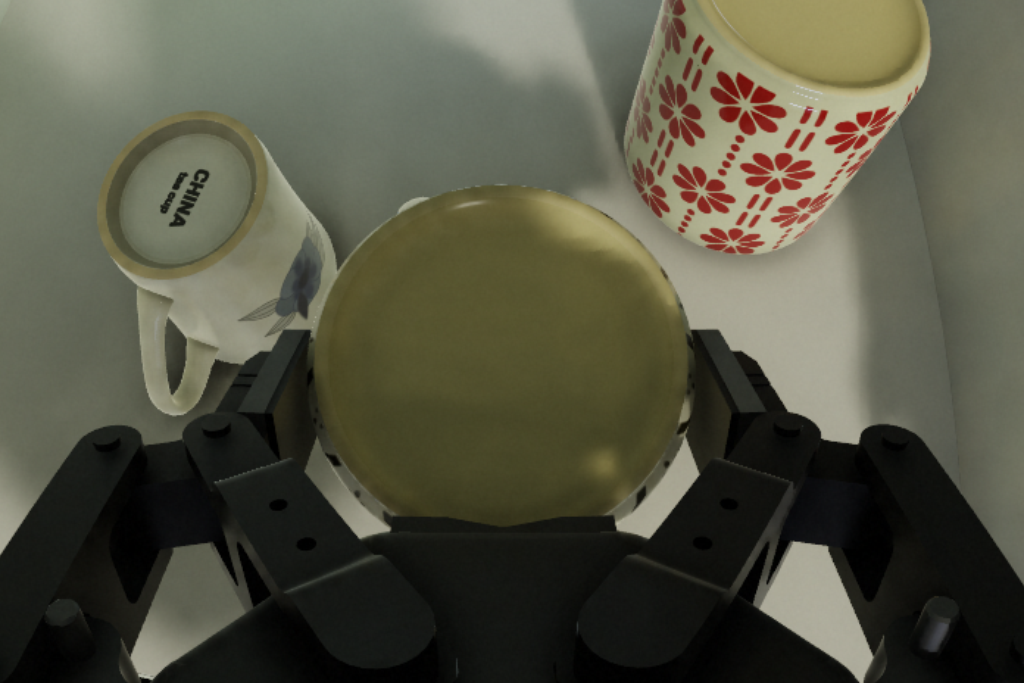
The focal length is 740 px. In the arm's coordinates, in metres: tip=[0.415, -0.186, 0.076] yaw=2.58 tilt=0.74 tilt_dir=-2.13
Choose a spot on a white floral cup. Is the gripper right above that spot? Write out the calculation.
White floral cup: at (258, 239)
Spot straight below the gripper: (500, 420)
Offset right in the picture ≈ -0.065 m
Offset up in the picture ≈ 0.035 m
Picture right, in the arm's axes = (cos(yaw), sin(yaw)) = (cos(2.58), sin(2.58)) = (-0.846, 0.533)
Picture up, in the arm's axes = (-sin(yaw), cos(yaw)) = (-0.533, -0.846)
Move = offset right × picture right + offset up × picture up = -0.065 × (-0.846, 0.533) + 0.035 × (-0.533, -0.846) = (0.036, -0.064) m
New position = tip + move = (0.415, -0.186) + (0.036, -0.064) = (0.451, -0.250) m
Distance to move = √(0.036² + (-0.064)²) = 0.073 m
Lined up (within 0.02 m)? 0.073 ≥ 0.02, so no
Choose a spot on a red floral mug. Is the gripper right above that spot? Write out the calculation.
Red floral mug: at (812, 62)
Spot straight below the gripper: (500, 420)
Offset right in the picture ≈ 0.081 m
Offset up in the picture ≈ 0.072 m
Picture right, in the arm's axes = (cos(yaw), sin(yaw)) = (cos(2.58), sin(2.58)) = (-0.846, 0.533)
Picture up, in the arm's axes = (-sin(yaw), cos(yaw)) = (-0.533, -0.846)
Move = offset right × picture right + offset up × picture up = 0.081 × (-0.846, 0.533) + 0.072 × (-0.533, -0.846) = (-0.107, -0.018) m
New position = tip + move = (0.415, -0.186) + (-0.107, -0.018) = (0.308, -0.204) m
Distance to move = √((-0.107)² + (-0.018)²) = 0.109 m
Lined up (within 0.02 m)? 0.109 ≥ 0.02, so no
